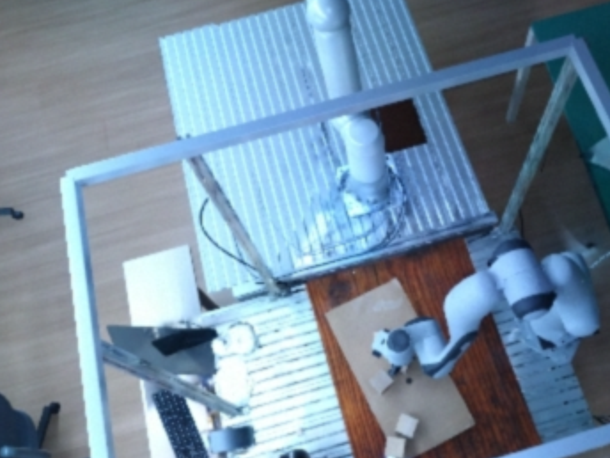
What's the z-distance of the dark grey panel at (x=190, y=361) from the camera? In cm, please.
224

Quick one: the spot at pixel (x=320, y=251) or the spot at pixel (x=73, y=205), which is farther out from the camera?
spot at pixel (x=320, y=251)

I need to know if the keyboard at (x=174, y=405) is closer than 400 centimeters to the camera. Reply YES or NO.
YES

Depth of the spot at pixel (x=497, y=286) from the viewer? In cm, please.
154

How far is the dark grey panel at (x=190, y=361) from the keyboard at (x=174, y=405)? In cm, please.
16

What's the distance from my viewpoint to the spot at pixel (x=467, y=183)? In cm, please.
228

Could you figure out which of the spot at pixel (x=538, y=409) and the spot at pixel (x=449, y=153) is farther away?
spot at pixel (x=449, y=153)

how far the spot at pixel (x=320, y=251) from the spot at pixel (x=497, y=286)
In cm, please.
84

